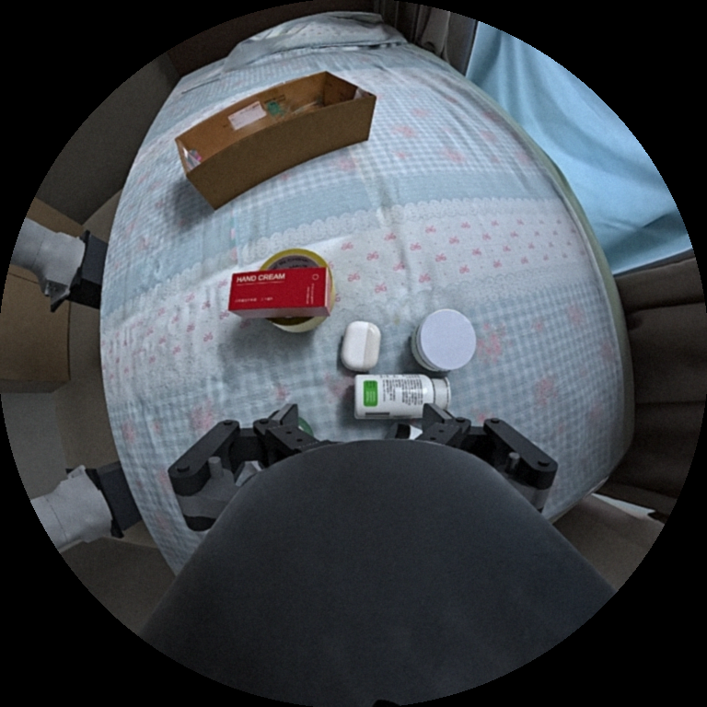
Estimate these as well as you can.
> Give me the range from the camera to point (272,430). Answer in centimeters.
It's roughly 9.4 centimeters from the lens.
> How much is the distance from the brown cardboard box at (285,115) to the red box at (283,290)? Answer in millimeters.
roughly 418 millimeters
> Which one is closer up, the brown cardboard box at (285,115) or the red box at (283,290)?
The red box is nearer the lens.
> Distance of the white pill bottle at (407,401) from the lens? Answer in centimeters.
Its depth is about 24.0 centimeters.
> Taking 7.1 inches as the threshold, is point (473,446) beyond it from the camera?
No
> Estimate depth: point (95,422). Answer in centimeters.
It's roughly 78.9 centimeters from the lens.
